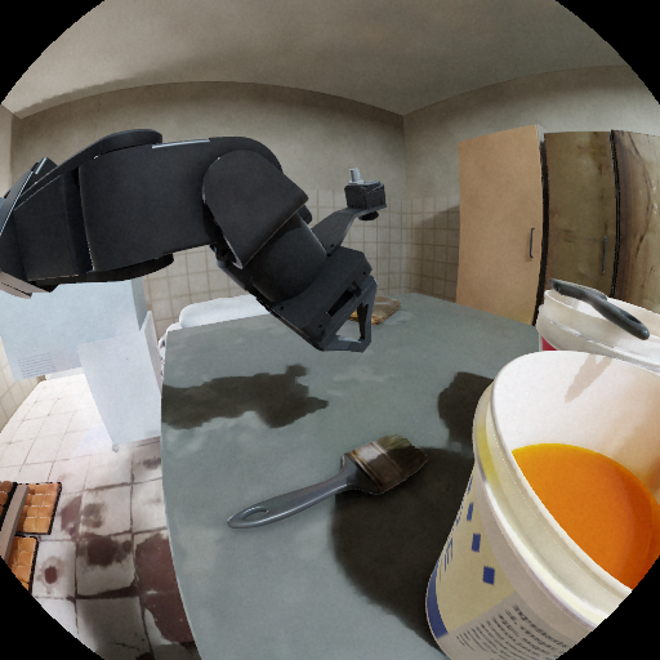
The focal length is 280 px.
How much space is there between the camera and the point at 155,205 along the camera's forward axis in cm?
10.3

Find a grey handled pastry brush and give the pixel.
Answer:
(369, 472)

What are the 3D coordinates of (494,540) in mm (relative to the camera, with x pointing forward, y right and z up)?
(60, 54, -69)

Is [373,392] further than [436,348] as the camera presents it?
No

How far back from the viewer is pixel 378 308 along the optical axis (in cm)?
79.6

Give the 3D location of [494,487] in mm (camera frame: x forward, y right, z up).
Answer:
(64, 50, -48)

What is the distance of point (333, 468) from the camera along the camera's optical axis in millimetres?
265

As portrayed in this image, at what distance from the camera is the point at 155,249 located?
0.367 feet

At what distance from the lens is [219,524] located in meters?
0.189

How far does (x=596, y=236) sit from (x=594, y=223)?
61mm

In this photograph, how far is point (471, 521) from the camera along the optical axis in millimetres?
83

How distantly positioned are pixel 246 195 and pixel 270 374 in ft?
1.254

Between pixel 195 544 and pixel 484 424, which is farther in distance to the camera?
pixel 195 544

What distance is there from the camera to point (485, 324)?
72.1cm

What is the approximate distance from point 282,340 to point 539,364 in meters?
0.545

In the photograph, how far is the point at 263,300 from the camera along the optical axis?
0.201 metres

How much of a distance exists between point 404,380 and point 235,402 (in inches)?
10.65
